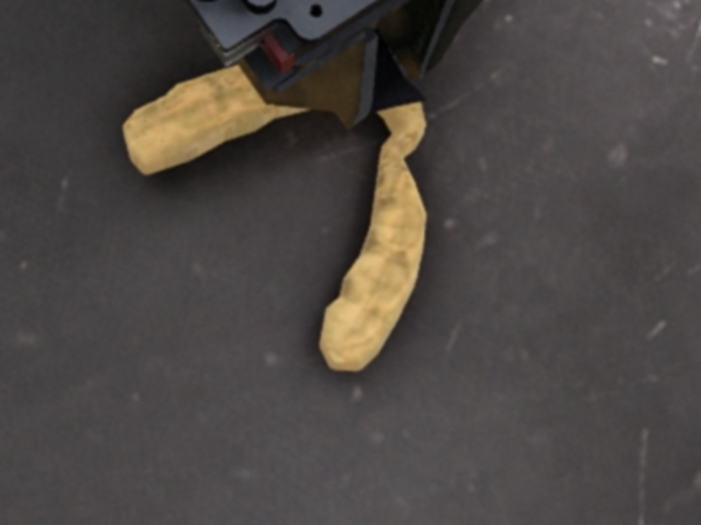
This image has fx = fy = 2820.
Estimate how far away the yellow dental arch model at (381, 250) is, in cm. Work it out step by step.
True size: about 5.7 cm
Opposite edges: (351, 370), (420, 103)
Size in the image = sqrt((420 - 351)^2 + (370 - 103)^2) = 276 px
Depth = focal length * true size / size in the image = 2820 * 5.7 / 276 = 58.2 cm
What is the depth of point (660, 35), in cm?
60.0
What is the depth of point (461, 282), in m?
0.588
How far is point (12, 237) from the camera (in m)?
0.592
